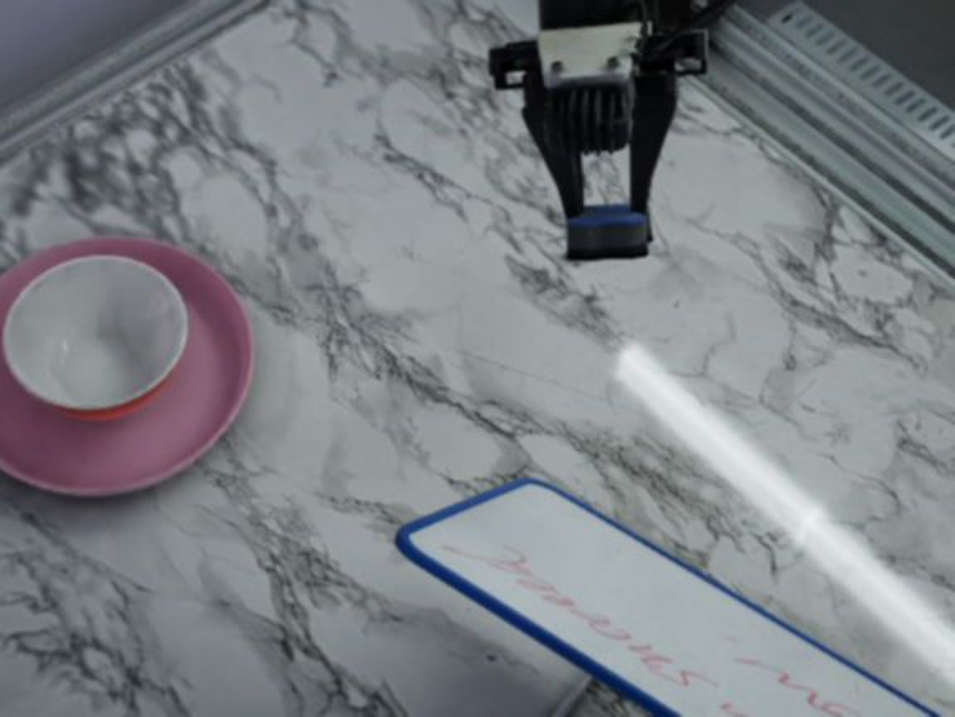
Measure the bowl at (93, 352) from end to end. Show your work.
True size ≈ 11.6 cm
Edge pixels: (3, 337), (185, 337)
Apparent size = 185 - 3 = 182 px
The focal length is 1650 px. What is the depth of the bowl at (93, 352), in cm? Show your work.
Depth = focal length * true size / apparent size = 1650 * 11.6 / 182 = 105.2 cm
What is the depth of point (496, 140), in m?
1.206
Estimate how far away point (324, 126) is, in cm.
121.9
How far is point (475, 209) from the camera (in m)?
1.172
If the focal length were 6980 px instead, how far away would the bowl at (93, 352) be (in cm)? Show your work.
Depth = focal length * true size / apparent size = 6980 * 11.6 / 182 = 444.9 cm
